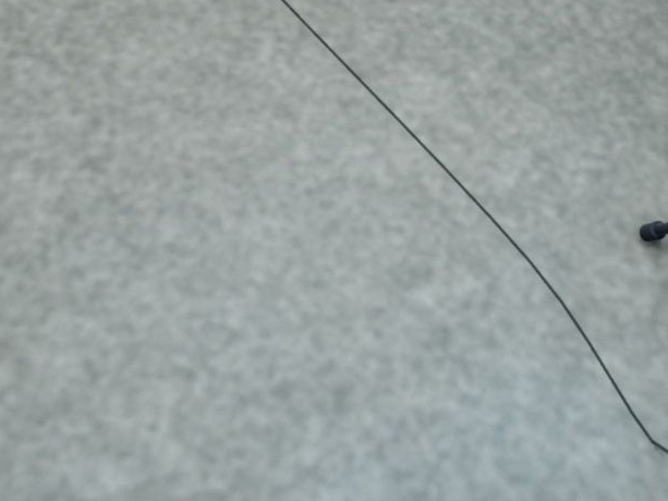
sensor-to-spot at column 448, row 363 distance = 1.14 metres
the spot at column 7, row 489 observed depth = 1.03 metres
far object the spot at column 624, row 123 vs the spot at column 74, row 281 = the spot at column 624, row 123
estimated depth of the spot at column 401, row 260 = 1.20 metres
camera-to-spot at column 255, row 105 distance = 1.31 metres
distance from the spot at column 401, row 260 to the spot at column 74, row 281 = 0.42 metres
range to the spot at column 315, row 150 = 1.28 metres
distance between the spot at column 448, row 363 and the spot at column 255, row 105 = 0.46 metres
